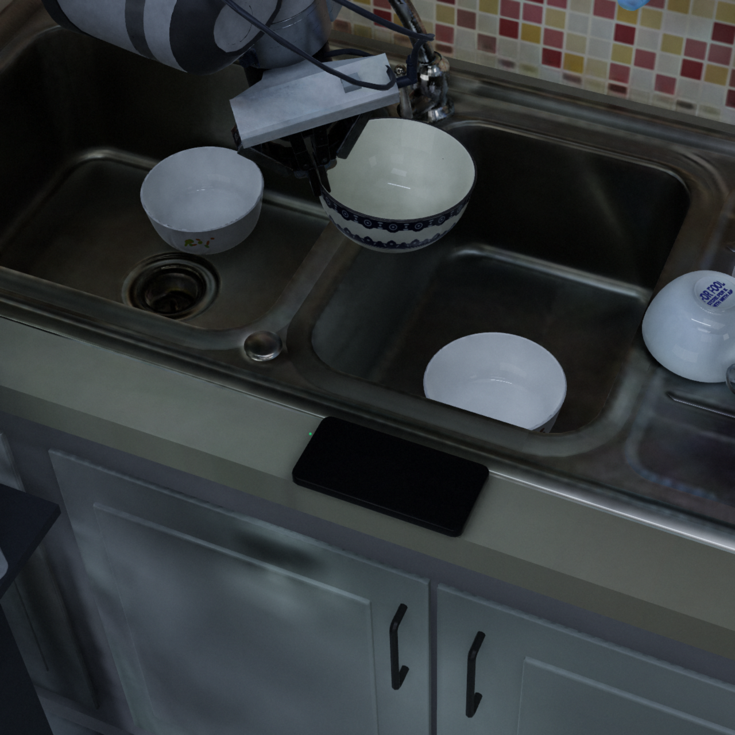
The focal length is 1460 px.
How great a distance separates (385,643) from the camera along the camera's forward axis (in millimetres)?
1403

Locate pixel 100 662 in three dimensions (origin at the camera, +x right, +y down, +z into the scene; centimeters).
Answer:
(-31.8, 35.0, 173.8)

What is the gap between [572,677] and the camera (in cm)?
129.7

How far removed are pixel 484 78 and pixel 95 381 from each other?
56.3cm

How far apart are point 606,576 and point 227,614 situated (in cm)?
47.1

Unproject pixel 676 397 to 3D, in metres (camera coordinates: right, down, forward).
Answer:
(0.274, 0.027, 1.297)

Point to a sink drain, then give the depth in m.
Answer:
(178, 294), 1.715 m

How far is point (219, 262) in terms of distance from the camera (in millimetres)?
1700

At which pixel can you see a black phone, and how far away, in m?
[332,469], 1.231 m

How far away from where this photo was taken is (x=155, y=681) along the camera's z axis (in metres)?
1.68

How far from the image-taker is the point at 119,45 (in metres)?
1.12

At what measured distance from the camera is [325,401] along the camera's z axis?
1.29 m

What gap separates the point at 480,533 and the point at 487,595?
0.11 meters

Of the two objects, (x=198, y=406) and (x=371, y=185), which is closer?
(x=198, y=406)

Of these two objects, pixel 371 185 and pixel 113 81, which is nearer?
pixel 371 185

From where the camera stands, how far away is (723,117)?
1528mm

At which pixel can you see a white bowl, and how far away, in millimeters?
[201,212], 1748 millimeters

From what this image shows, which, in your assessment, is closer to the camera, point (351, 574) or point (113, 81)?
point (351, 574)

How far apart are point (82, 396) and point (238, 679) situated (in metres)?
0.43

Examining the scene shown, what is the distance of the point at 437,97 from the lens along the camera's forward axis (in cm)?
153.3
